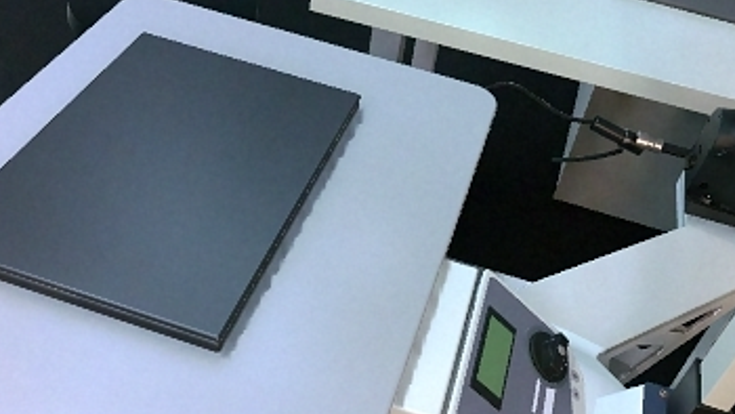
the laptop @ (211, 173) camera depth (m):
0.683
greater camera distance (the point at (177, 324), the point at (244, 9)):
point at (244, 9)
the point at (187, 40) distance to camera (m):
0.856
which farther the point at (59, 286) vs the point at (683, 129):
point at (683, 129)
